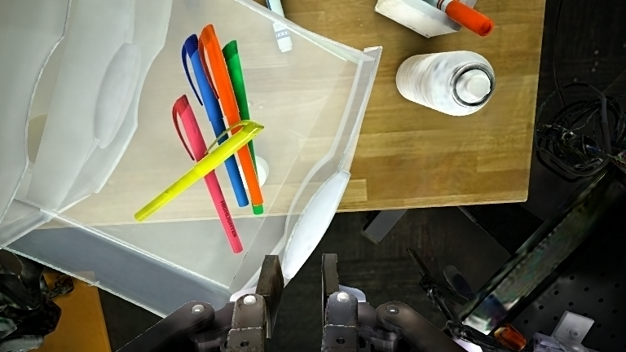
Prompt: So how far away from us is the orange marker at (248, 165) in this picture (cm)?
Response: ~30.2 cm.

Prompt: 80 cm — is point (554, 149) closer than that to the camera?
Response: Yes.

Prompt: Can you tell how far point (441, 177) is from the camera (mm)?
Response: ~468 mm.

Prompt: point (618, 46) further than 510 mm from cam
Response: Yes.

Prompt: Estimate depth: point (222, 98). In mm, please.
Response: ~287 mm.

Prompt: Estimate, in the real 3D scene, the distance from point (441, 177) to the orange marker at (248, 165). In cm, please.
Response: ~26.2 cm.

